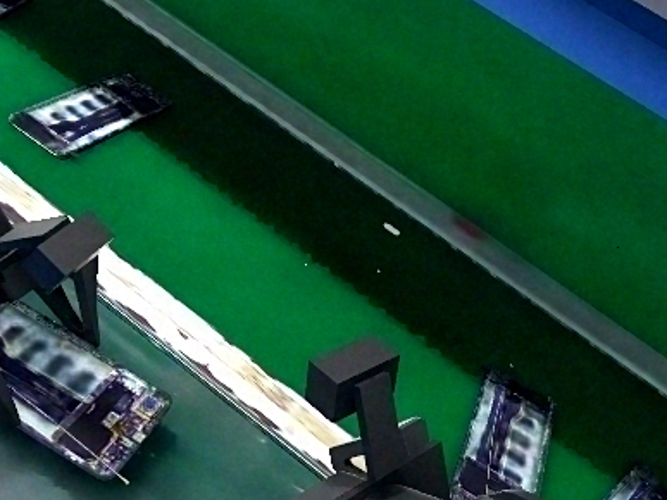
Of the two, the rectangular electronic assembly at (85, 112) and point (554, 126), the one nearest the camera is the rectangular electronic assembly at (85, 112).
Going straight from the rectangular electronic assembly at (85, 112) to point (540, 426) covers twenty-two inches.
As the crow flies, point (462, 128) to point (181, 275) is twenty-one inches.
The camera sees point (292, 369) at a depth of twenty-six inches.
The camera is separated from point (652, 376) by thirty-two inches.
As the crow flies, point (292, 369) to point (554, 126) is twenty-eight inches.
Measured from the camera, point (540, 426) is twenty-seven inches away.
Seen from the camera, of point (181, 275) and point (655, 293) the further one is point (655, 293).
